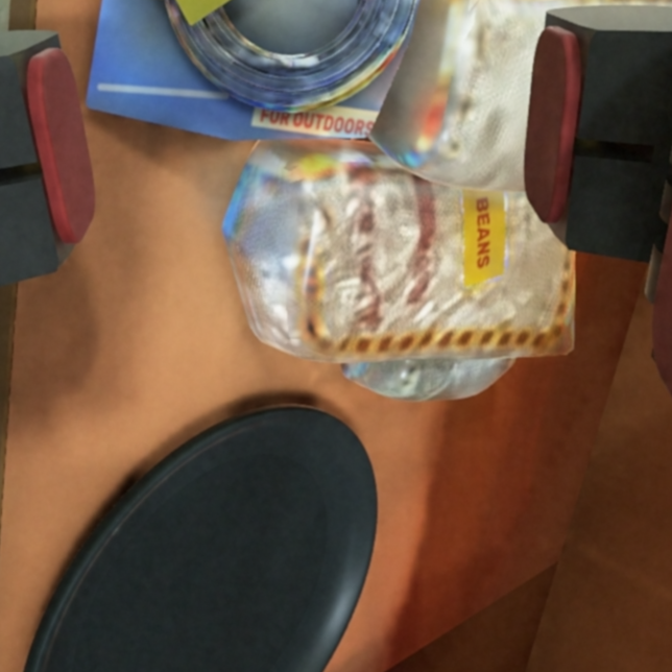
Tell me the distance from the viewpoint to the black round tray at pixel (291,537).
approximately 18.7 inches
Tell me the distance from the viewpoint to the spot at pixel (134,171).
approximately 12.4 inches
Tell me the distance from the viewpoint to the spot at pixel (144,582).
approximately 15.2 inches
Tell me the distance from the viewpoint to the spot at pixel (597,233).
approximately 5.3 inches
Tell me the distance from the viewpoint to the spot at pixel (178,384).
approximately 14.5 inches
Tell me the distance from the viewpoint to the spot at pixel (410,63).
approximately 12.2 inches
